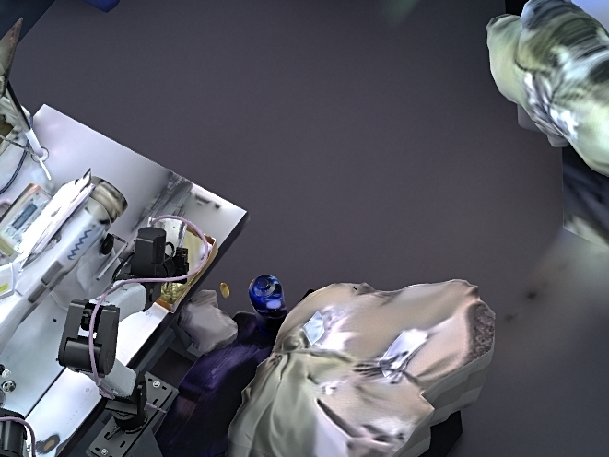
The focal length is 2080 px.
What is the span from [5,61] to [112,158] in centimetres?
35.6

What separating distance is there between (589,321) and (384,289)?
1.666 ft

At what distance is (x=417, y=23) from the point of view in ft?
18.164

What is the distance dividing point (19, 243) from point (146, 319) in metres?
0.323

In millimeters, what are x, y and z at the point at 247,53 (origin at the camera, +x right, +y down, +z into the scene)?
(-153, -466, 5551)

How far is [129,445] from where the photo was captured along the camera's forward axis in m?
4.129

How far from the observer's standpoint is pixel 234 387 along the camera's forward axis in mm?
4458

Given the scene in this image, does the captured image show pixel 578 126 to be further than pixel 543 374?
No

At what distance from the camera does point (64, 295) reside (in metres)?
4.264

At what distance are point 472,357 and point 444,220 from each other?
0.893 m

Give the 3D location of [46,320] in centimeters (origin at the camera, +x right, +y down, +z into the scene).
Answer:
(-53.9, 19.2, 433.3)

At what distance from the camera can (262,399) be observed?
4379 mm

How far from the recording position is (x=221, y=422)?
174.58 inches

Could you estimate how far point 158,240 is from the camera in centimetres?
406.2

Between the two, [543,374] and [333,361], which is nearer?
[333,361]

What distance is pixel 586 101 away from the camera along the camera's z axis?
4.470 meters

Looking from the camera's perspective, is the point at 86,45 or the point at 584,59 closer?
the point at 584,59
